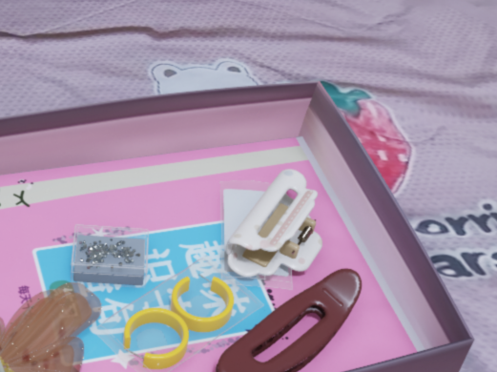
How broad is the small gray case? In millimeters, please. It's about 45 millimetres across.
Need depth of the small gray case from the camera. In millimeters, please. I'd estimate 605 millimetres.
